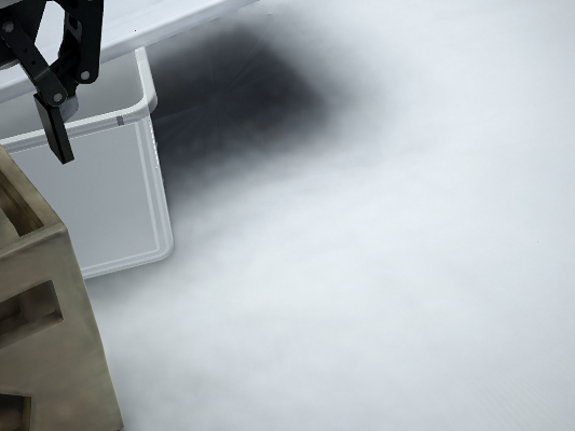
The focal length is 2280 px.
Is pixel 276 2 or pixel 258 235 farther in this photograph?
pixel 276 2

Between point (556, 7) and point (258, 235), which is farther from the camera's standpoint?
point (556, 7)

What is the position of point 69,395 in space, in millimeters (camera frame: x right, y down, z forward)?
(-120, 100, 1258)

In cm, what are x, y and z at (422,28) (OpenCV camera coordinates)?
(9.2, -12.8, 155.7)

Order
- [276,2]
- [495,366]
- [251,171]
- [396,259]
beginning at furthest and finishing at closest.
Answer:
[276,2] > [251,171] > [396,259] > [495,366]

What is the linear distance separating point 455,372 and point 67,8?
297 mm

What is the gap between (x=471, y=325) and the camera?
1301mm

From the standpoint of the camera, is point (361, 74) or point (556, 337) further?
point (361, 74)

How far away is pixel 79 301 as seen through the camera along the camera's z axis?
122.8 cm

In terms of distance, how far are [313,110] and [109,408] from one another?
12.30 inches

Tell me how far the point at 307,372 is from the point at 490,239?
0.483 ft

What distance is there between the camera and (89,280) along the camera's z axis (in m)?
1.403

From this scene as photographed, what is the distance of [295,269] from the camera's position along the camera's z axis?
1.373m

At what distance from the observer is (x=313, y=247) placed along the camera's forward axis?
138.7 centimetres

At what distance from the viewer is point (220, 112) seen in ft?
4.996

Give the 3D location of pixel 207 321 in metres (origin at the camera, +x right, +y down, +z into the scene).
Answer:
(-0.047, 0.063, 1.349)

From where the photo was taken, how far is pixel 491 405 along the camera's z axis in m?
1.245

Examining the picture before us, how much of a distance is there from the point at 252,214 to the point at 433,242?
0.407ft

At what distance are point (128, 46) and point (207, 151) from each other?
0.136 m

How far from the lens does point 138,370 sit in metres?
1.326

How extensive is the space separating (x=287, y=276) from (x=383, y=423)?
15.2 cm

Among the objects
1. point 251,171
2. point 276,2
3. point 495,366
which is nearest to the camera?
point 495,366

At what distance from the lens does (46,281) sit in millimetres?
1261
